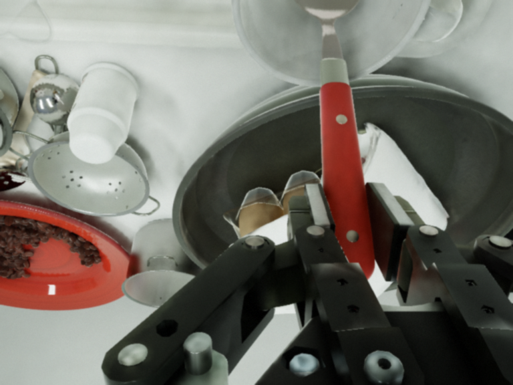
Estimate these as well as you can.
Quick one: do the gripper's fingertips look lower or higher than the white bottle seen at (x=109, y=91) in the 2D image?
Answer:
lower
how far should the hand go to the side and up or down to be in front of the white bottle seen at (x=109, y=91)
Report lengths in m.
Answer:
left 0.135; up 0.019
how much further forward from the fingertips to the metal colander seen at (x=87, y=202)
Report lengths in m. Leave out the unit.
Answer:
0.198
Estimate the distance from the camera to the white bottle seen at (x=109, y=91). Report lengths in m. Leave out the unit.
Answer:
0.290
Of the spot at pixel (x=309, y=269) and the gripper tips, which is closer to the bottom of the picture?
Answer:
the spot at pixel (x=309, y=269)
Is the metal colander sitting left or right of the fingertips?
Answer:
left
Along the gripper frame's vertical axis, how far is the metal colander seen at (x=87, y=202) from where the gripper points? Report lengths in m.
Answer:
down 0.094
